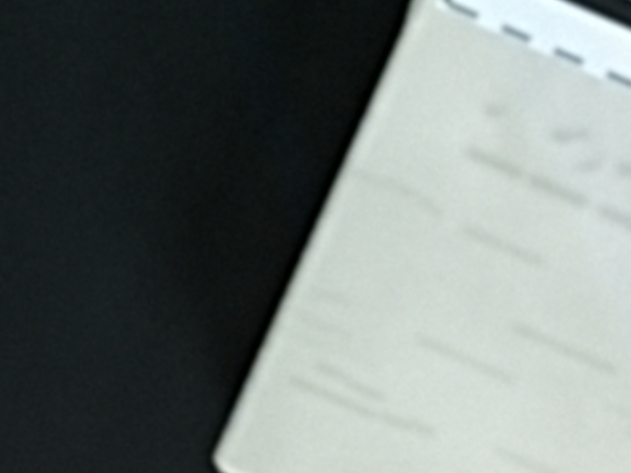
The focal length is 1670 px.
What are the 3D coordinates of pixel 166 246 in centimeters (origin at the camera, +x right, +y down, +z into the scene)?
(-1.3, 0.1, 14.6)

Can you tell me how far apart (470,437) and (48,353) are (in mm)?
46

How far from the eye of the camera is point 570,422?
0.378 ft

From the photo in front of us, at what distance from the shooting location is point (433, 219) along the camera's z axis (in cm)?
11.6

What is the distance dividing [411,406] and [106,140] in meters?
0.04

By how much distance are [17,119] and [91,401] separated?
0.03 meters

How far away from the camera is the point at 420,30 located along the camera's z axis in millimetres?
116

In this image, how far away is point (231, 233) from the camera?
146 millimetres

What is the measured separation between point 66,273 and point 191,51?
22 mm

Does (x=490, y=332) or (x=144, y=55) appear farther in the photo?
(x=144, y=55)

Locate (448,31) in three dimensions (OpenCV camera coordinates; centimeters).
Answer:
(0.9, -1.4, 11.6)

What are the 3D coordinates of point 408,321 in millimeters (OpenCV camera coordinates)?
(6, 6, 116)

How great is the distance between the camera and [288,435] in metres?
0.12

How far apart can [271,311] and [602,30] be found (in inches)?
1.73

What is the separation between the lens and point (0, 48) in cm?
14.7

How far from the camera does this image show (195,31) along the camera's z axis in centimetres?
14.7

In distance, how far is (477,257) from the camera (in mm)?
116

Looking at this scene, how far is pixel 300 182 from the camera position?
0.15m
